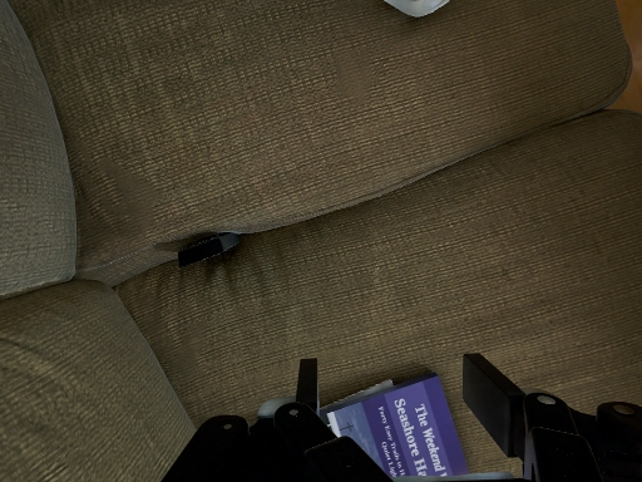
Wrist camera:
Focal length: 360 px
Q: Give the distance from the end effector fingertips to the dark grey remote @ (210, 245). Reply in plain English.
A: Right now, the dark grey remote @ (210, 245) is 23.0 cm from the gripper tips.
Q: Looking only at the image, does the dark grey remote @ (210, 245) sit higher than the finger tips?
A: Yes.
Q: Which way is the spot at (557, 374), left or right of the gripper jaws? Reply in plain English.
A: The side of the gripper that the spot at (557, 374) is on is the right.
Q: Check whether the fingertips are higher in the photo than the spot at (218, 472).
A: Yes.
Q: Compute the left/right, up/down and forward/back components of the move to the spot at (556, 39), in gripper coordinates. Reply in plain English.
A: The hand-frame displacement from the fingertips to the spot at (556, 39) is 21.4 cm to the right, 24.1 cm up and 22.9 cm forward.
